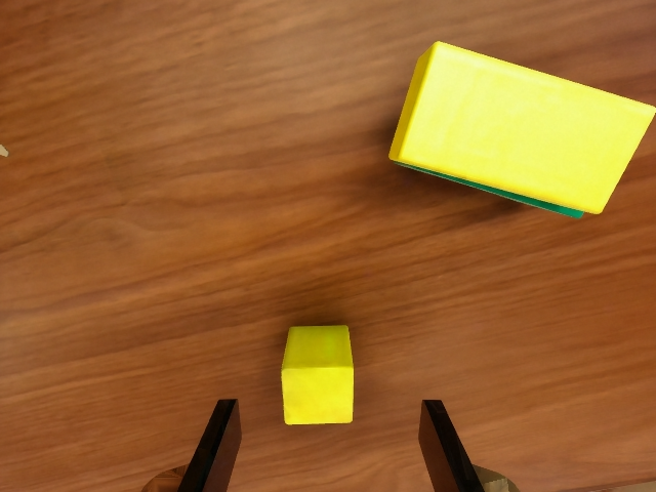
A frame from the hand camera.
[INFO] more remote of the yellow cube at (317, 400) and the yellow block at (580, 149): the yellow cube
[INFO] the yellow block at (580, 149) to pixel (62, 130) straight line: 17.8 cm
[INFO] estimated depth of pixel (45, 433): 16.9 cm
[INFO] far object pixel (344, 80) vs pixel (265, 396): pixel (265, 396)
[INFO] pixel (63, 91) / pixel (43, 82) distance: 0.7 cm
